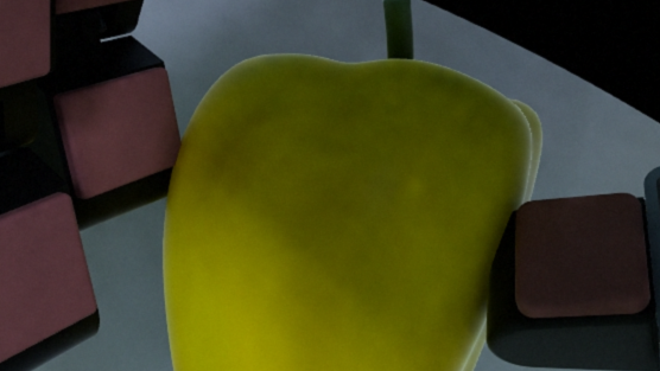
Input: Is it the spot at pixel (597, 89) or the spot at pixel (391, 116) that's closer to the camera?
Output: the spot at pixel (391, 116)
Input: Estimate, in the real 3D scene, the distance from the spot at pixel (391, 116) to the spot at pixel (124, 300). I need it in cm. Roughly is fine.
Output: around 16 cm
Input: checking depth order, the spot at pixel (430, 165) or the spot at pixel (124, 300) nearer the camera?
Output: the spot at pixel (430, 165)
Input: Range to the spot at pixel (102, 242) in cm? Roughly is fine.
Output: around 28 cm
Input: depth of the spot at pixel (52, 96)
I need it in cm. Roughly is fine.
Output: around 15 cm
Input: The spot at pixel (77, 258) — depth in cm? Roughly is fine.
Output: around 14 cm
